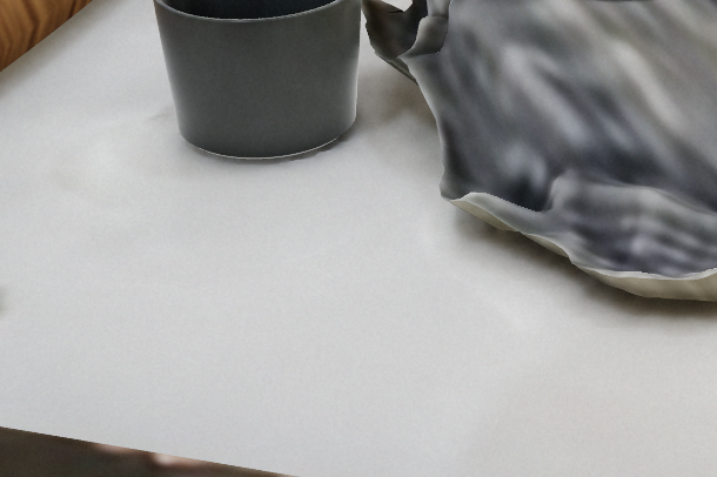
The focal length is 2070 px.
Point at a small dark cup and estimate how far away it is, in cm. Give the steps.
Position in the image: (255, 47)
Opposite edges: (163, 53), (359, 53)
Size in pixels = 359 - 163 = 196 px
Actual size ≈ 5.5 cm
Depth = focal length × actual size / size in pixels = 2070 × 5.5 / 196 = 58.1 cm
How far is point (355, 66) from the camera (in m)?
0.59
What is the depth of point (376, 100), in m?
0.61
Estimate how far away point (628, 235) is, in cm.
50.2
